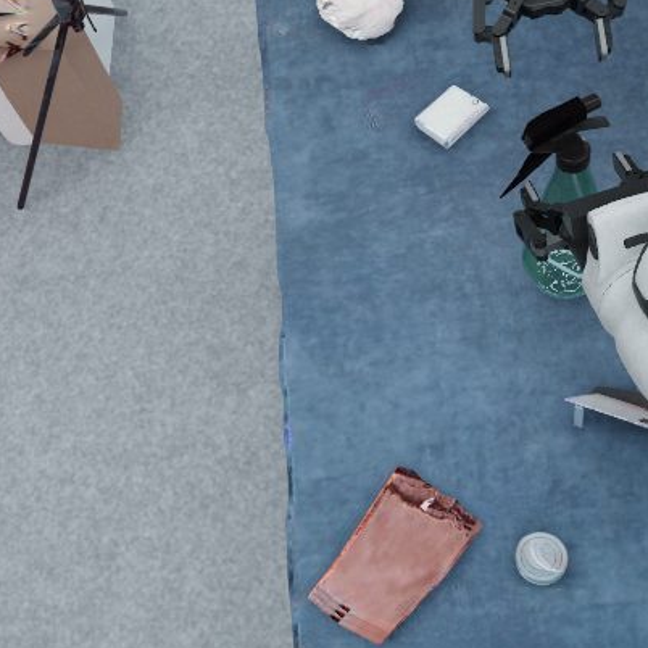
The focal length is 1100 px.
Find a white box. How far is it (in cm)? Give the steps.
Pixel: (450, 108)
Opposite edges: (428, 135), (472, 95)
Size in pixels = sqrt((472 - 428)^2 + (135 - 95)^2) = 59 px
True size ≈ 7.4 cm
Depth = focal length * true size / size in pixels = 1100 * 7.4 / 59 = 138.0 cm
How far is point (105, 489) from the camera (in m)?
2.15
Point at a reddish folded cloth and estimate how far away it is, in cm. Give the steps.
Pixel: (410, 526)
Opposite edges: (348, 629), (442, 493)
Size in pixels = sqrt((442 - 348)^2 + (629 - 493)^2) = 165 px
True size ≈ 18.2 cm
Depth = focal length * true size / size in pixels = 1100 * 18.2 / 165 = 121.3 cm
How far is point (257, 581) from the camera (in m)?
2.00
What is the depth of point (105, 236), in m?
2.40
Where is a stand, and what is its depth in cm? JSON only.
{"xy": [626, 410], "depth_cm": 116.3}
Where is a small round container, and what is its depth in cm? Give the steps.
Pixel: (540, 547)
Opposite edges: (514, 558), (567, 558)
Size in pixels = 567 - 514 = 53 px
True size ≈ 5.3 cm
Depth = focal length * true size / size in pixels = 1100 * 5.3 / 53 = 110.0 cm
